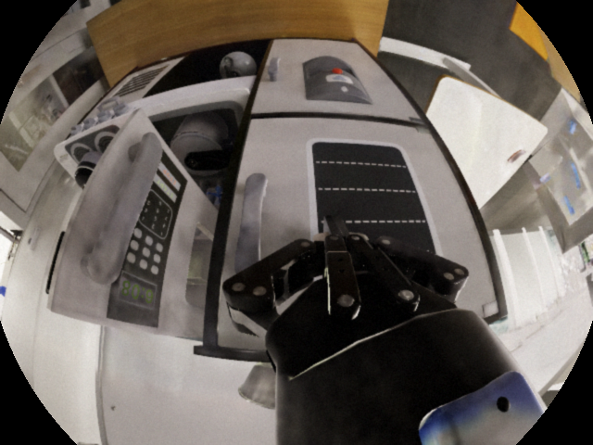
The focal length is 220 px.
The z-distance from the camera to pixel (295, 231) is 18.9cm.
The z-distance from the camera to pixel (213, 120) is 39.2cm.
The z-distance from the camera to pixel (332, 102) is 29.6cm.
The z-distance from the camera to pixel (490, 282) is 15.8cm.
